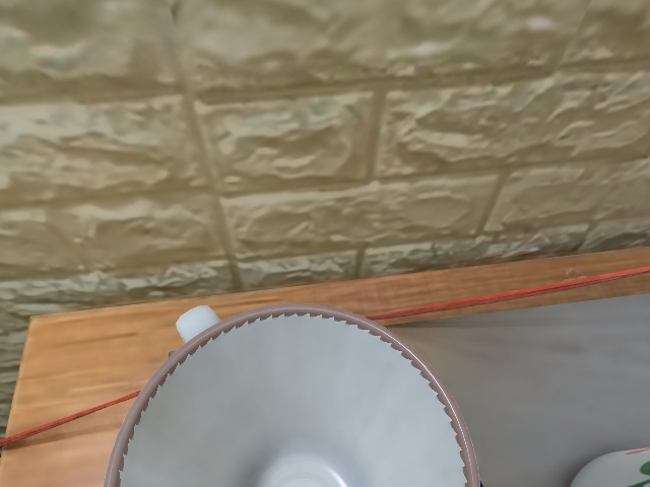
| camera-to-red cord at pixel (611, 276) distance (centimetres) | 22 |
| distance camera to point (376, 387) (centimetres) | 14 |
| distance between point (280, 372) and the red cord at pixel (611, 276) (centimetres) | 16 |
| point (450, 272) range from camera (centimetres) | 38 |
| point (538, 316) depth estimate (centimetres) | 26 |
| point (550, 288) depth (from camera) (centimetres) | 22 |
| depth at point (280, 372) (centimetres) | 15 |
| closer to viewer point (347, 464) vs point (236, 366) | point (236, 366) |
